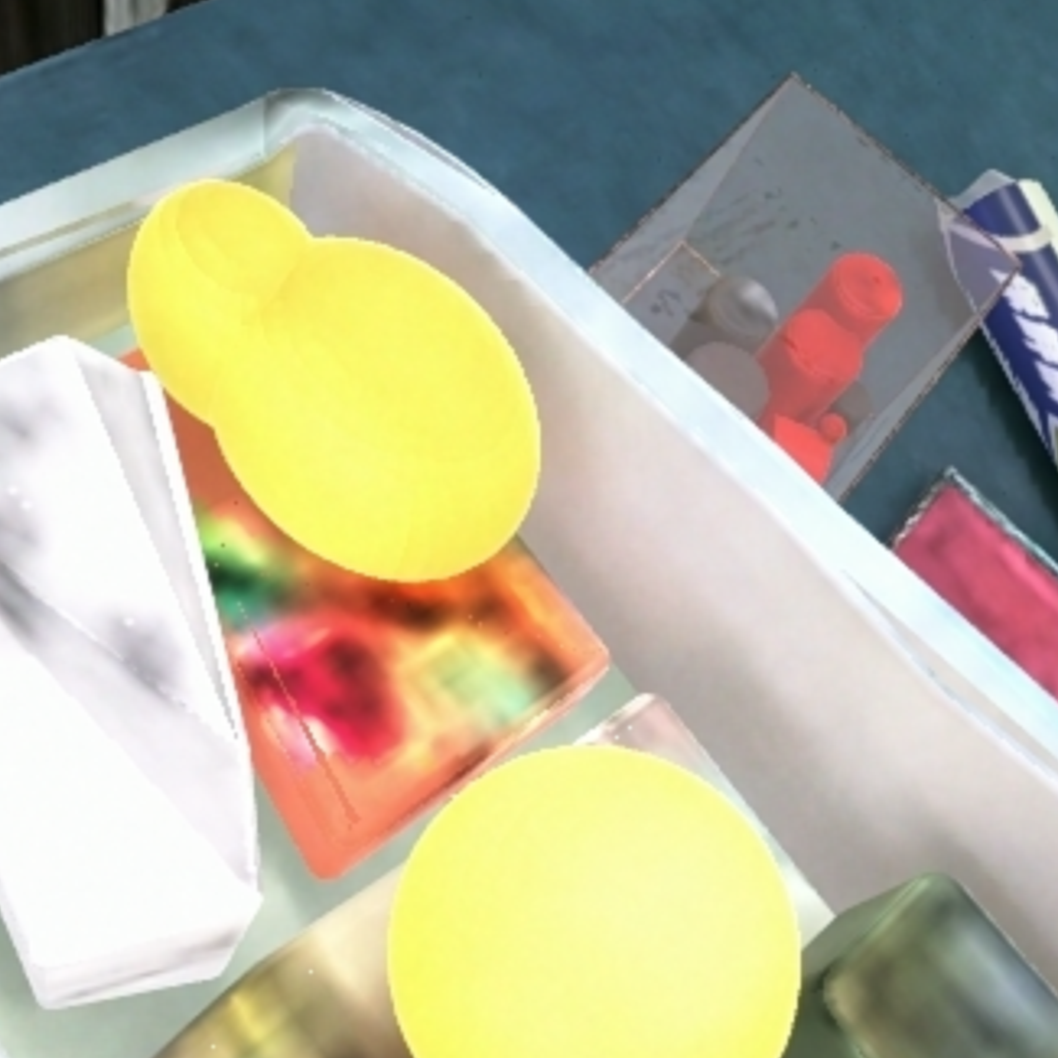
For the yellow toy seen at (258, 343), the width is 3 cm.
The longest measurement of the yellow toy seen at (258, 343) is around 4 cm.
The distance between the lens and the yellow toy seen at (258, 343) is 12 cm.
